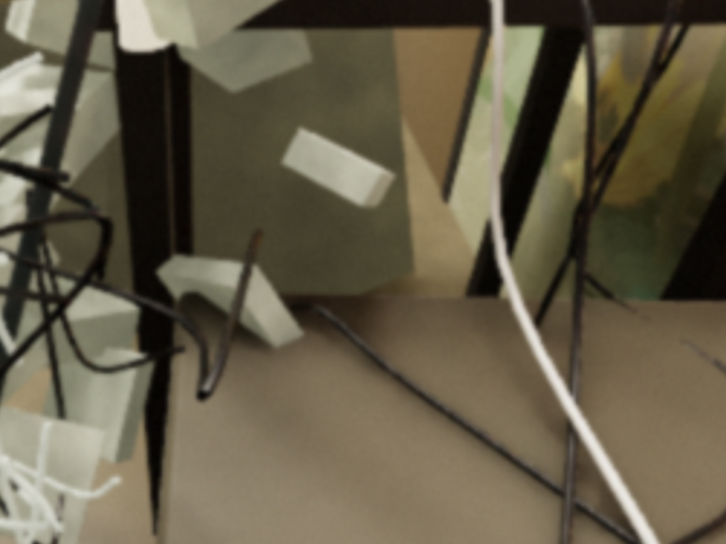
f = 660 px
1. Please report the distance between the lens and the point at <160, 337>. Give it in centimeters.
66.0 centimetres
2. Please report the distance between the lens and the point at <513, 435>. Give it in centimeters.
49.3 centimetres
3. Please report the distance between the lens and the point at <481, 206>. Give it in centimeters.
152.2 centimetres
